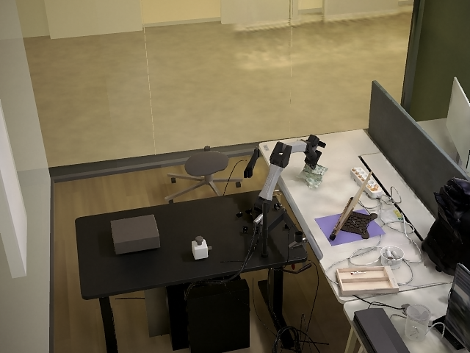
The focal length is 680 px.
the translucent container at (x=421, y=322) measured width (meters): 0.10
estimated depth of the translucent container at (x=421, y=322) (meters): 3.05
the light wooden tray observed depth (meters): 3.44
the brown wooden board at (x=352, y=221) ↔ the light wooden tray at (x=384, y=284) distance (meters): 0.53
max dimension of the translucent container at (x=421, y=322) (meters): 0.17
